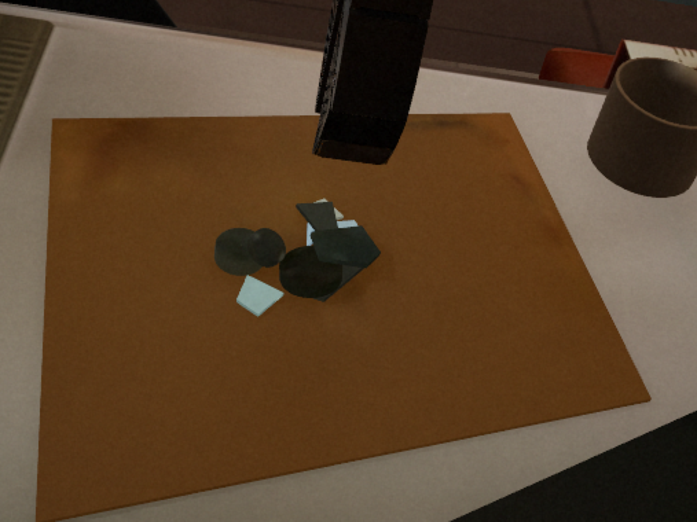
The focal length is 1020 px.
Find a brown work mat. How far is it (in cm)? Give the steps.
Pixel: (447, 294)
Edges: (44, 322), (562, 218)
Size in pixels = √((562 − 44)² + (322 − 218)²) = 528 px
Physical size ≈ 23.4 cm
Depth = focal length × physical size / size in pixels = 1020 × 23.4 / 528 = 45.2 cm
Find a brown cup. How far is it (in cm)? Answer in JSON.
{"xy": [655, 121], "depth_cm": 48.5}
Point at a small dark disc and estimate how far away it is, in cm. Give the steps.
Pixel: (325, 278)
Edges: (279, 271), (341, 271)
Size in pixels = 341 − 279 = 62 px
Physical size ≈ 2.5 cm
Depth = focal length × physical size / size in pixels = 1020 × 2.5 / 62 = 41.1 cm
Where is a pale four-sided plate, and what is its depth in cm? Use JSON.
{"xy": [249, 298], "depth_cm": 40.8}
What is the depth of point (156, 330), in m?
0.391
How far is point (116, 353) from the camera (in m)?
0.379
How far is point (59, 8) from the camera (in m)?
1.241
